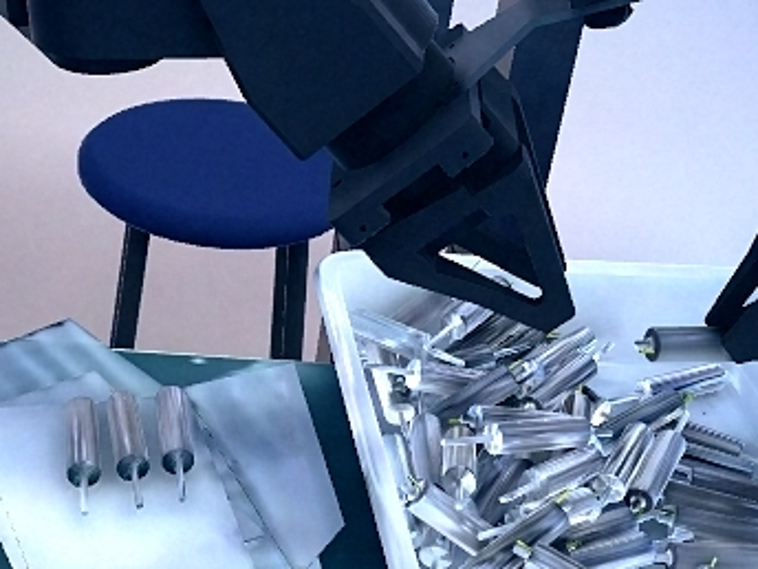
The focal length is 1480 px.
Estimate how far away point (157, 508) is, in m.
0.64
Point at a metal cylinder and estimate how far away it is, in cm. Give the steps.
Position in the image: (699, 347)
Endpoints: (635, 344), (719, 344)
Apparent size = 719 - 635 = 84 px
Real size ~ 3.5 cm
Distance = focal length * real size / apparent size = 1480 * 3.5 / 84 = 61.7 cm
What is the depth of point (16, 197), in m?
2.45
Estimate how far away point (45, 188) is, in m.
2.49
